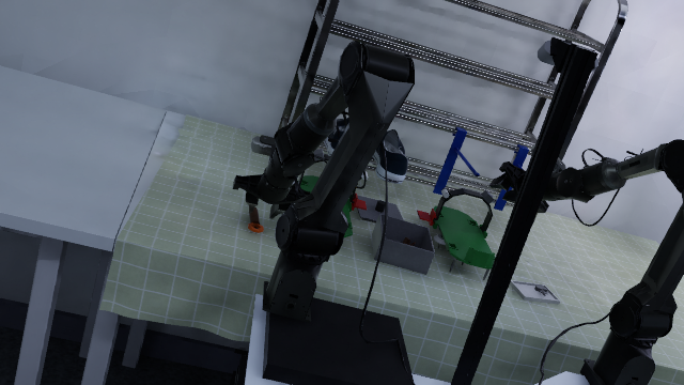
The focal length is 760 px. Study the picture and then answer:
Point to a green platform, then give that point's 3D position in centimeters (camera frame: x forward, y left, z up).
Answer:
[457, 227], at (170.3, -26.0, -7.8)

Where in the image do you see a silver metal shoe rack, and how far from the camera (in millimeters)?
(321, 24), 1703 millimeters

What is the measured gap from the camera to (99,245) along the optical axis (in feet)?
4.23

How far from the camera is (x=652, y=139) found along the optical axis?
2.11 meters

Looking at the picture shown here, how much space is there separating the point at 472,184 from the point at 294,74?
0.54 m

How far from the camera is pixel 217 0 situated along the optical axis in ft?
6.14

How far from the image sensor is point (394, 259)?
1517 millimetres

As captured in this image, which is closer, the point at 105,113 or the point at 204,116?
the point at 105,113

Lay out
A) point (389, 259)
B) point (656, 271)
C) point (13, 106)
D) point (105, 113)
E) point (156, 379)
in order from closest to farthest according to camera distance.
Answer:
point (656, 271)
point (389, 259)
point (13, 106)
point (105, 113)
point (156, 379)

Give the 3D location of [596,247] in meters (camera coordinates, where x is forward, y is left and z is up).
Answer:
(2.018, -0.677, -0.146)

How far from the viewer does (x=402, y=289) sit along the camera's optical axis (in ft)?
4.74

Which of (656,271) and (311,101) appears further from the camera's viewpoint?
(311,101)

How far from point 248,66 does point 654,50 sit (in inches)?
42.05

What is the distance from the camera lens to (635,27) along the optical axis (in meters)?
1.98

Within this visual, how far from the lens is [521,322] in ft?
4.83

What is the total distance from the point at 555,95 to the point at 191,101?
1126 millimetres

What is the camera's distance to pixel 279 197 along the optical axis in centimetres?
137.5

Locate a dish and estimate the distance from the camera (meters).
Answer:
(529, 294), 1.591 meters

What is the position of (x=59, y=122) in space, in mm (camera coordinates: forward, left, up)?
(1671, 622, 154)

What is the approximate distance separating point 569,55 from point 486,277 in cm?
65.9
